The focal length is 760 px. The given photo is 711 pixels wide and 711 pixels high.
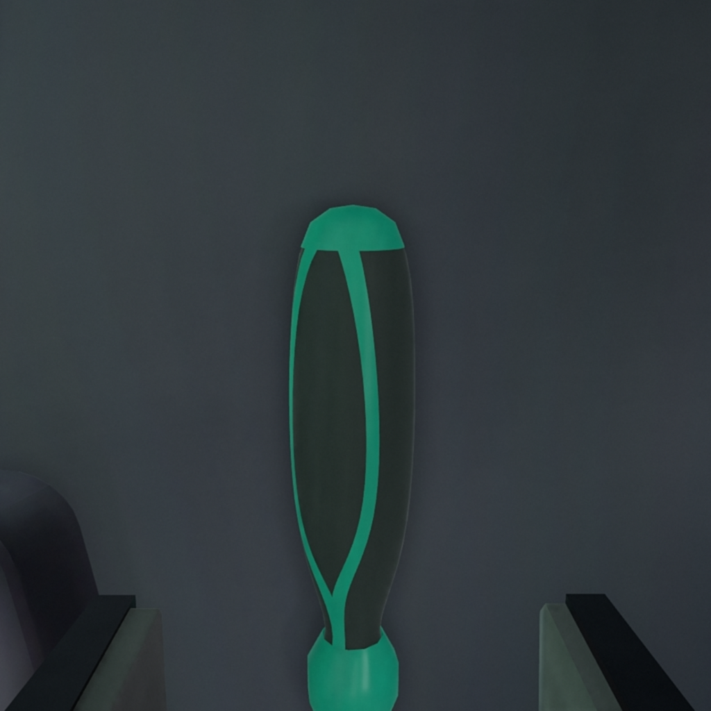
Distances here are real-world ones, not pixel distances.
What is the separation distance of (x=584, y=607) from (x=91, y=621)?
49 millimetres

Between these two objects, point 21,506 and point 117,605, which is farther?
point 21,506

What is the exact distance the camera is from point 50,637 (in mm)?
107

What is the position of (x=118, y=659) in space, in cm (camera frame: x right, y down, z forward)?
(-2.1, 2.7, 6.9)

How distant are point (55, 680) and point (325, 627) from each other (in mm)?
70

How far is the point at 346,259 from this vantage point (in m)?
0.11

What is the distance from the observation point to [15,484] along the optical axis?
11.3cm

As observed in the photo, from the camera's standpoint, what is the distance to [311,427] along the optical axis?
0.380 feet

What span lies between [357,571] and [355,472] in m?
0.02

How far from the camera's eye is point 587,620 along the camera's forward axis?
74mm

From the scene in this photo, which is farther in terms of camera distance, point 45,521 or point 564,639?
point 45,521

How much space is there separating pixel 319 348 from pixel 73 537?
4.8 centimetres

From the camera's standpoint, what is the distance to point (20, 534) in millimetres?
106

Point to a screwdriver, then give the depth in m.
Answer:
(345,424), 0.113 m

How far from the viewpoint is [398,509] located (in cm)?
12.1

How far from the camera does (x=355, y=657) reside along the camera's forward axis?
4.99 inches

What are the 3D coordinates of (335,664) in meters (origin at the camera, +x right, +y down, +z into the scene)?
(-0.003, 0.051, 0.127)
